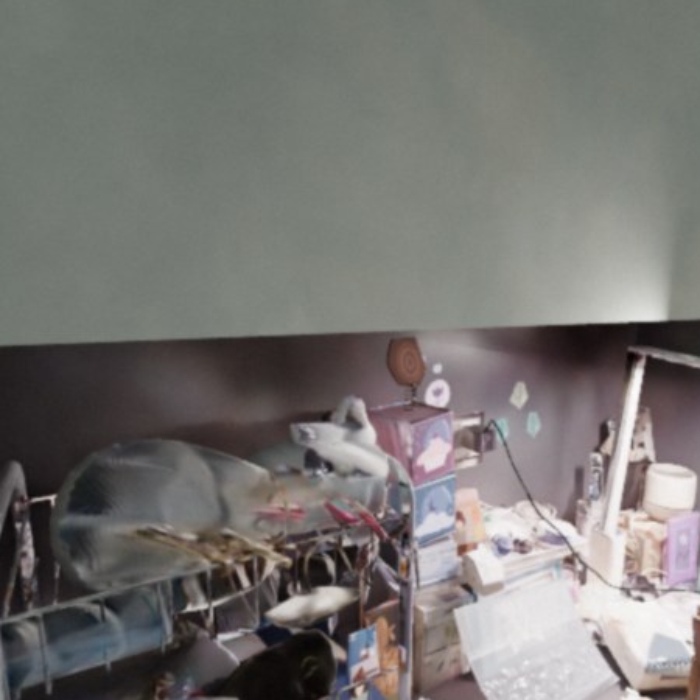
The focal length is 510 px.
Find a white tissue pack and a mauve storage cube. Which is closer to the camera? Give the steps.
White tissue pack: at (651, 629), depth ≈ 75.3 cm
Mauve storage cube: at (403, 428), depth ≈ 67.1 cm
Compare the depths: 67.1 < 75.3
Closer to the camera: mauve storage cube
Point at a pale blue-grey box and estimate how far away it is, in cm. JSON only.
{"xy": [445, 562], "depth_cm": 71.5}
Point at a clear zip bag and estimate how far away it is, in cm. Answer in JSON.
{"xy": [549, 666], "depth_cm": 72.0}
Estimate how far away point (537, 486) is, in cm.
103.3
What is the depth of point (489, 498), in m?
0.967
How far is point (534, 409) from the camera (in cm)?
99.2
